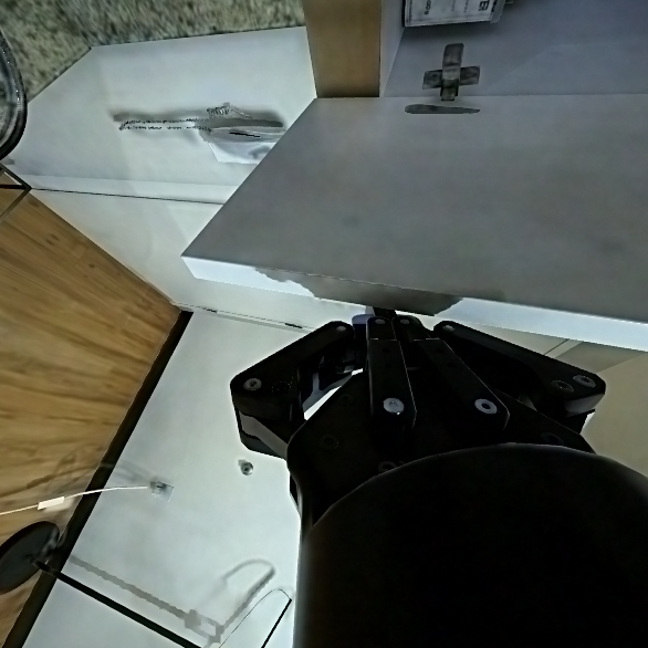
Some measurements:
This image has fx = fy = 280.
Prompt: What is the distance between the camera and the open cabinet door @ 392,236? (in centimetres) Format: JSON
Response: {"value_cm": 15.0}

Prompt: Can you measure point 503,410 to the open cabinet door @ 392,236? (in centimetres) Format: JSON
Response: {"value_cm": 10.4}

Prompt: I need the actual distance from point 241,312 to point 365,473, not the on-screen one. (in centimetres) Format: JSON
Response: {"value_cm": 177.4}

